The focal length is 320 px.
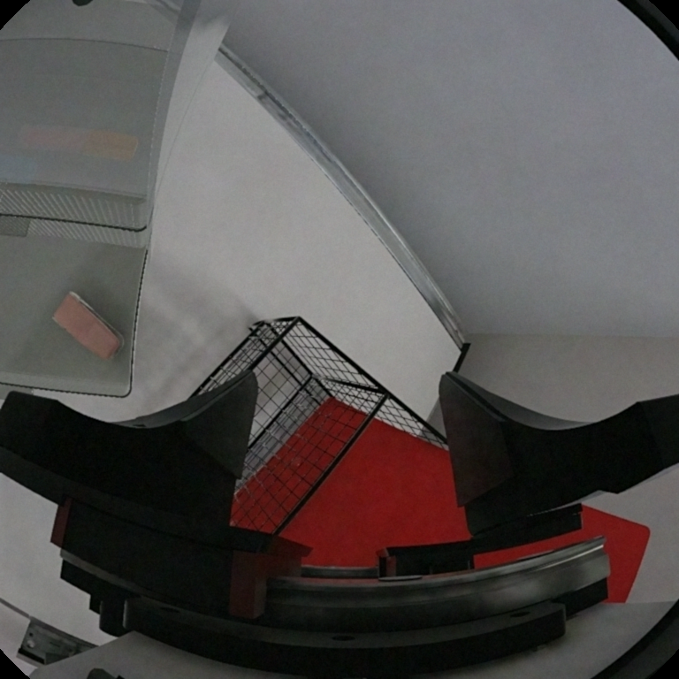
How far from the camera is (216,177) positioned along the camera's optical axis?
29.0 centimetres

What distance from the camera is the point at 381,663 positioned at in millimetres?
18

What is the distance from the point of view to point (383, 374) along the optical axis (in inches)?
16.72

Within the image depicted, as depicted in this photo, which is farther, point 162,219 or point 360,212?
point 360,212

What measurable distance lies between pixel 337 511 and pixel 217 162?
1.174 feet

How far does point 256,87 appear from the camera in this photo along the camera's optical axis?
0.328m

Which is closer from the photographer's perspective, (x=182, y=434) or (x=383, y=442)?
(x=182, y=434)

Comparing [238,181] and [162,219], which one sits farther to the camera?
[238,181]

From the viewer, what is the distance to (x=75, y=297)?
190 mm

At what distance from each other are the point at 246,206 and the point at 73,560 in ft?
1.118

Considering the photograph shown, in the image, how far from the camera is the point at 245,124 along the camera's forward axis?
302mm

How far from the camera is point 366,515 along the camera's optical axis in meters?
0.211

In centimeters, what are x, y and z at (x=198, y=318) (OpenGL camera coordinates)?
(-13.8, 2.0, -29.0)

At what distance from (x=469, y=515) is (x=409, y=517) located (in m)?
0.105

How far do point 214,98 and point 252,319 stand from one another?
0.272 metres

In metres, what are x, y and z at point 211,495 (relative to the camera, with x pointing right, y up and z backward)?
(-0.046, -0.056, -0.097)

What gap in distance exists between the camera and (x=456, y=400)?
0.123 m
